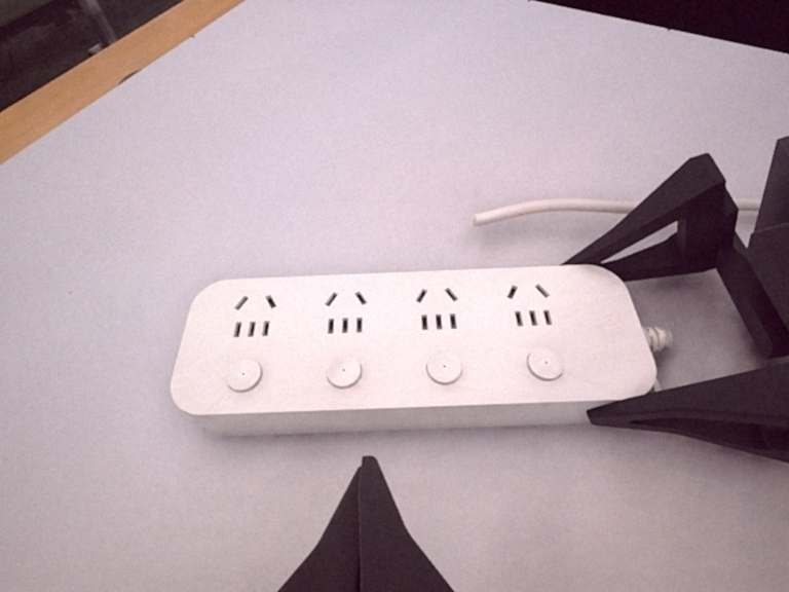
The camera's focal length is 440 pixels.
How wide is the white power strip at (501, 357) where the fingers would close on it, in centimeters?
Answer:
7.2 centimeters
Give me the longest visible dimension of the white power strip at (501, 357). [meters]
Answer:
0.221 meters
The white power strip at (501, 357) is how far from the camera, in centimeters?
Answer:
18.7 centimeters
